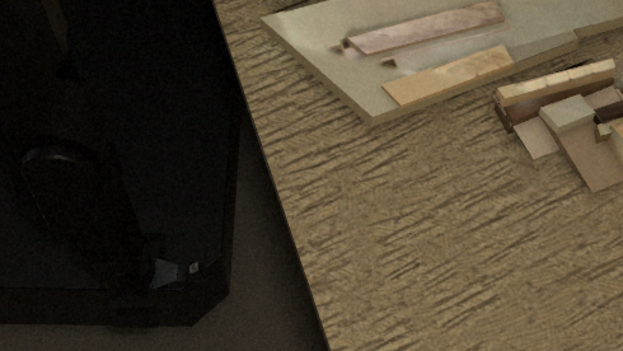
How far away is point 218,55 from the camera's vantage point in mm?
2062

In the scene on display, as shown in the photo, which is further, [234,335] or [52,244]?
[234,335]

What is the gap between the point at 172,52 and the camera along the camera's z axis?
2064 mm

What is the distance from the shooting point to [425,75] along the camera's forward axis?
1397 millimetres

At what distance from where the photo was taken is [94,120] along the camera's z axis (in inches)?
55.48

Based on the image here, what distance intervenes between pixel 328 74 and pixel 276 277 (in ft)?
2.71

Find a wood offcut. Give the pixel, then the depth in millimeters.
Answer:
(586, 150), 1397 millimeters

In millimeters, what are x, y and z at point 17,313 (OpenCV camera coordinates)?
(-496, 233, 2024)

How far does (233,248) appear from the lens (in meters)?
2.19

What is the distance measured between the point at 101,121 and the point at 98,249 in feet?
0.82

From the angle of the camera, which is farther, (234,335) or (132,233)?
(234,335)

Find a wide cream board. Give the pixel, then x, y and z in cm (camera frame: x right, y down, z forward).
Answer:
(580, 5), at (34.6, -21.9, 144.7)

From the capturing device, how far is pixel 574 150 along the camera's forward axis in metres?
1.39

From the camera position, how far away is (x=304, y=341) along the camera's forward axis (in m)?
2.12

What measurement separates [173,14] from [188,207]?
0.38m

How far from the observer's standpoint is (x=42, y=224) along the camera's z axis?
193.6 centimetres

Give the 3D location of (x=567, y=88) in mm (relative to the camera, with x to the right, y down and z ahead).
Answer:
(320, -109, 1411)

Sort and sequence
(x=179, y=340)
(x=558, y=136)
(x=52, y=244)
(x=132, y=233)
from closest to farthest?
(x=558, y=136), (x=132, y=233), (x=52, y=244), (x=179, y=340)

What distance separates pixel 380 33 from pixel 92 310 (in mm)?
842
